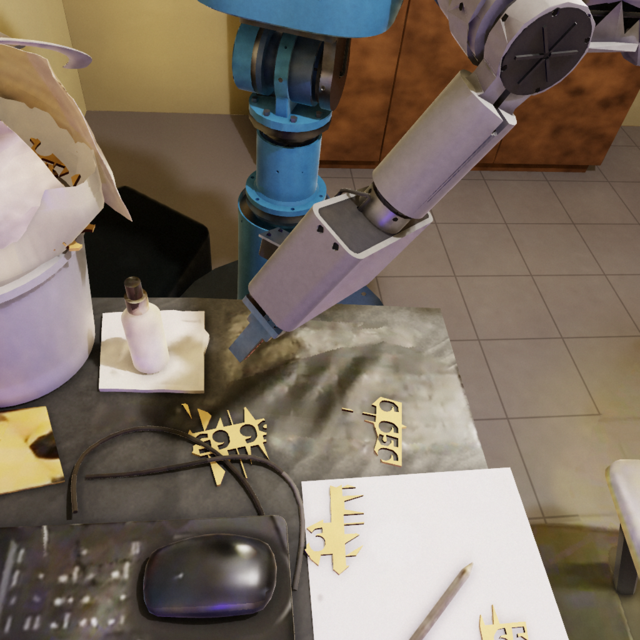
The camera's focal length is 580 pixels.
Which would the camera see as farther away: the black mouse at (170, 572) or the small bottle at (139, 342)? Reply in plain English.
Of the two, the black mouse at (170, 572) and the small bottle at (139, 342), the farther is the small bottle.
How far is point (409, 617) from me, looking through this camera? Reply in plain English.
The camera sees point (409, 617) at a depth of 46.0 cm.
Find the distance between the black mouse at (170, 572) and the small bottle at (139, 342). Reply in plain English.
The direct distance between the black mouse at (170, 572) and the small bottle at (139, 342) works out to 21.3 cm.
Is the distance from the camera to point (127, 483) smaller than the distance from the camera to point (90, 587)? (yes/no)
no
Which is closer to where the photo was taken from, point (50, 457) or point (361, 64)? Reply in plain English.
Measured from the camera, the closer of point (50, 457) and point (361, 64) is point (50, 457).
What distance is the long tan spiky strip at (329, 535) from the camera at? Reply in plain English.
The estimated depth of the long tan spiky strip at (329, 535) from the camera is 49.5 cm.
